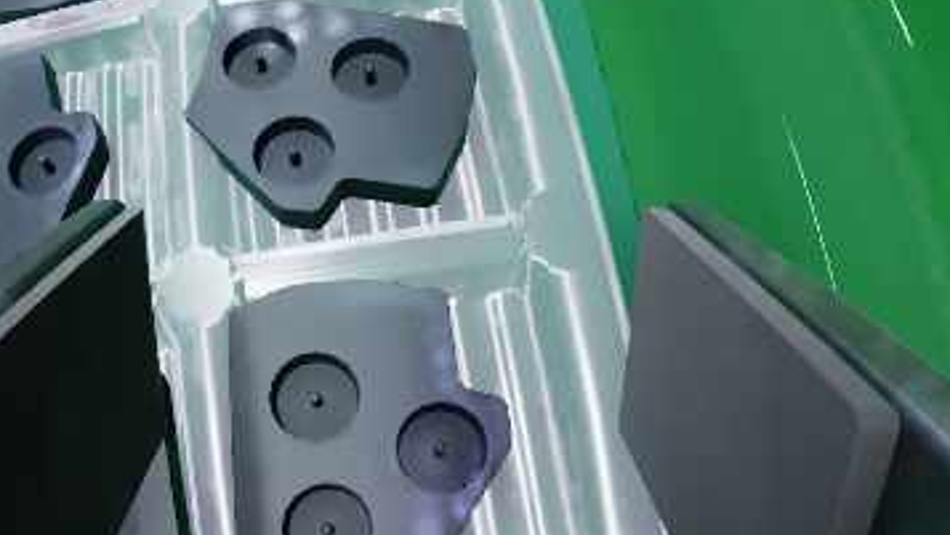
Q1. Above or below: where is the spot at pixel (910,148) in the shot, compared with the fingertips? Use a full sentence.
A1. The spot at pixel (910,148) appears above the fingertips in the shot.

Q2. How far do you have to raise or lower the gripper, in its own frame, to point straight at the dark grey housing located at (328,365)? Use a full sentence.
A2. The up/down offset of the dark grey housing located at (328,365) from the tool axis, in the end effector's frame, is 1.7 centimetres down.

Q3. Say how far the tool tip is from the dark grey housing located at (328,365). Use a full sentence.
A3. From the end effector fingertips to the dark grey housing located at (328,365) it is 3.3 centimetres.

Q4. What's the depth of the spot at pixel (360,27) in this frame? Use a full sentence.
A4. The spot at pixel (360,27) appears at a camera distance of 13.8 centimetres.

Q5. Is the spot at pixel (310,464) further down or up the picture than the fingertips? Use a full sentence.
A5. The spot at pixel (310,464) is further down in the picture.

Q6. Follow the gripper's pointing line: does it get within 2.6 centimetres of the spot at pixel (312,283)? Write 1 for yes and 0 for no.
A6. 1

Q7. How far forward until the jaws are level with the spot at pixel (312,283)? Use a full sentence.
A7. Along the gripper's pointing direction, the spot at pixel (312,283) lies ahead of the fingertips by 3.1 centimetres.

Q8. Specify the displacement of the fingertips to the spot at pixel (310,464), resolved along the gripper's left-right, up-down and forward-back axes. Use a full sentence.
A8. Using the gripper's own axes, the move from the fingertips to the spot at pixel (310,464) is 1.2 centimetres to the left, 2.7 centimetres down and 1.4 centimetres forward.

